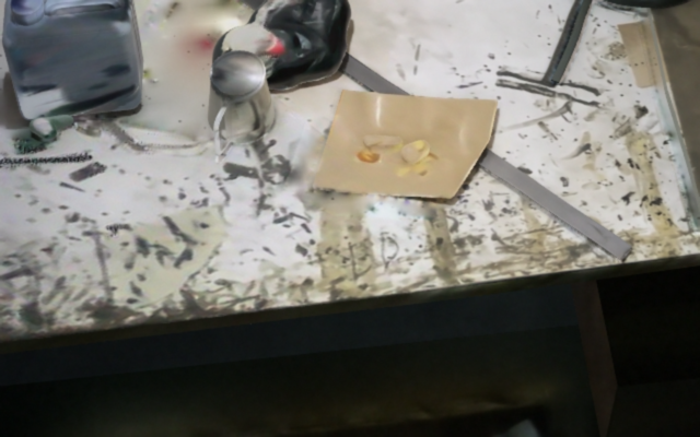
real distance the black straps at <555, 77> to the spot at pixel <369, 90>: 28 cm
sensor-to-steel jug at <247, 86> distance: 262 cm
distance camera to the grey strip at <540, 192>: 262 cm
